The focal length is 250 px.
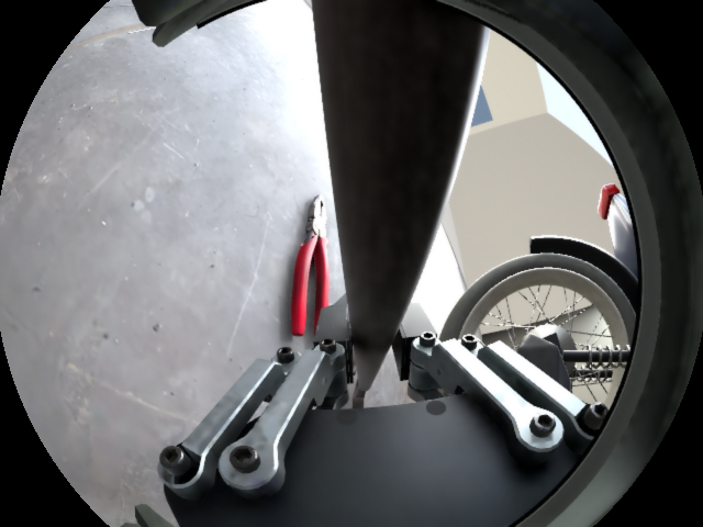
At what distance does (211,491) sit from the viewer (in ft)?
0.09

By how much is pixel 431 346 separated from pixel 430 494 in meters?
0.05

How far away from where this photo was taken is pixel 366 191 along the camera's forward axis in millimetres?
29

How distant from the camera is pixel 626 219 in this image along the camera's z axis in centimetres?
34.5

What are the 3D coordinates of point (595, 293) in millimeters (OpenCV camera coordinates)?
(591, 73, 383)

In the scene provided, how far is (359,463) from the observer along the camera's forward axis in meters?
0.04

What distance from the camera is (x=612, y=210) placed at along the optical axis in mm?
426

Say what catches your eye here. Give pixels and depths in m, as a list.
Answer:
- red handled pliers (314, 235): 0.350 m

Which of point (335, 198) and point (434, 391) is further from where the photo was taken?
point (434, 391)

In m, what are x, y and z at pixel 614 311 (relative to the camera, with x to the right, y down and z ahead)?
(0.608, 0.110, 0.327)

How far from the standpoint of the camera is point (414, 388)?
7.4cm

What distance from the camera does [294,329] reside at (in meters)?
0.28

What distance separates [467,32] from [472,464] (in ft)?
0.20

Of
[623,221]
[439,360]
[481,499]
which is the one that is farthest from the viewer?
[623,221]

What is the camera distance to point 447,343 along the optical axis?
0.06 meters

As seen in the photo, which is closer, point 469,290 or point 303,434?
point 303,434

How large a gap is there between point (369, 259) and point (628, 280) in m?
0.78

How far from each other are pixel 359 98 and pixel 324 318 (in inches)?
3.36
